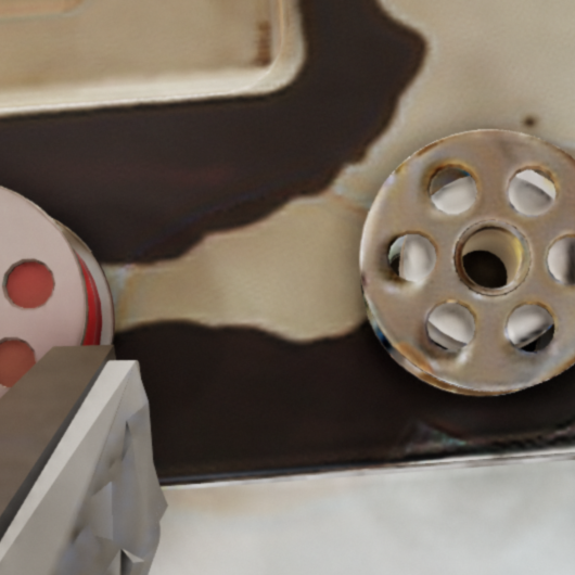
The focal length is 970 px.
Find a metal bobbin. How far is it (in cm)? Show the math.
Location: (536, 246)
Edges: (443, 137), (535, 383)
Apparent span = √((535 − 443)² + (383 − 137)²) = 263 px
Actual span ≈ 2.6 cm
Distance from the camera = focal length × actual span / apparent span = 970 × 2.6 / 263 = 9.6 cm
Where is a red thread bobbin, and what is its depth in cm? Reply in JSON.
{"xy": [36, 294], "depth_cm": 9.6}
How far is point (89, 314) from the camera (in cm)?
10.0
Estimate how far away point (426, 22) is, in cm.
11.0
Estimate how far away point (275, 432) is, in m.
0.106
